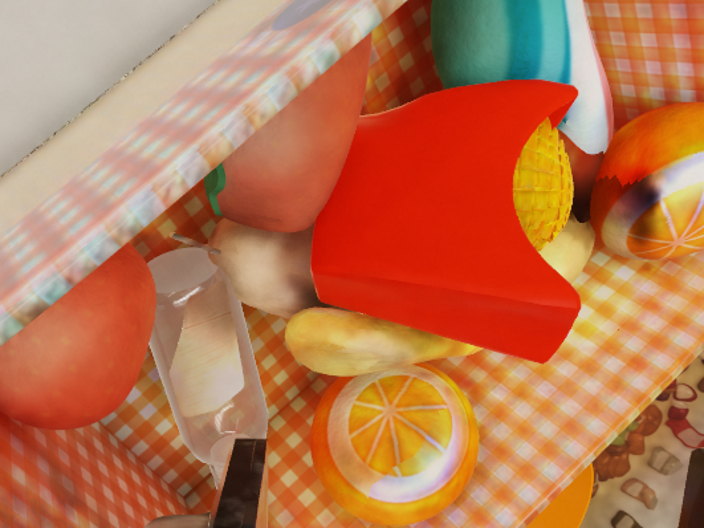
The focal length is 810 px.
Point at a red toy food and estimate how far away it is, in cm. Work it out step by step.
Location: (402, 178)
Edge pixels: (443, 90), (446, 338)
Span in the image = √((446 − 443)² + (338 − 90)²) = 248 px
Physical span ≈ 7.2 cm
Depth = focal length × physical span ÷ span in the image = 810 × 7.2 ÷ 248 = 23.5 cm
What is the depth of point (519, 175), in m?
0.223
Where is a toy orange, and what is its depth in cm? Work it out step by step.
Location: (385, 459)
Edge pixels: (312, 462), (478, 431)
Span in the image = √((478 − 312)² + (462 − 431)²) = 169 px
Physical span ≈ 5.4 cm
Depth = focal length × physical span ÷ span in the image = 810 × 5.4 ÷ 169 = 25.9 cm
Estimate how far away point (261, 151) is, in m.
0.205
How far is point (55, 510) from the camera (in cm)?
20.7
